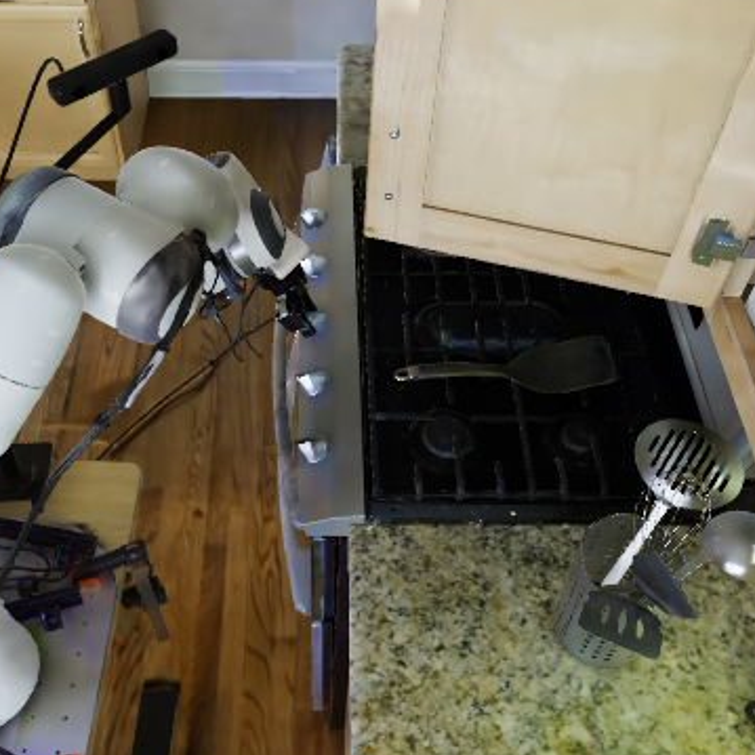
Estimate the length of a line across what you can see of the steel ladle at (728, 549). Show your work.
Actual size ≈ 7.1 cm
Edges: (728, 511), (728, 573)
Apparent size = 573 − 511 = 62 px
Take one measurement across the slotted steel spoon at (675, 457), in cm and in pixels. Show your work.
Actual size ≈ 10.9 cm
Edges: (660, 420), (697, 508)
Apparent size = √((697 − 660)² + (508 − 420)²) = 95 px
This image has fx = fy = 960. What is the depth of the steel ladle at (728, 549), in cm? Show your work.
Depth = focal length × actual size ÷ apparent size = 960 × 7.1 ÷ 62 = 109.9 cm
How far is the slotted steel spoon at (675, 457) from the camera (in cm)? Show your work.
Depth = focal length × actual size ÷ apparent size = 960 × 10.9 ÷ 95 = 110.1 cm
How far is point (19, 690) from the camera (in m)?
1.11
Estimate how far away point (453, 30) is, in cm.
80.3
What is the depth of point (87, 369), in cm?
269.7
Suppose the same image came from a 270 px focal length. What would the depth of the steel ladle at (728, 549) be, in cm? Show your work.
Depth = focal length × actual size ÷ apparent size = 270 × 7.1 ÷ 62 = 30.9 cm
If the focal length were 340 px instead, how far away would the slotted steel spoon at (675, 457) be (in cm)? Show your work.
Depth = focal length × actual size ÷ apparent size = 340 × 10.9 ÷ 95 = 39.0 cm
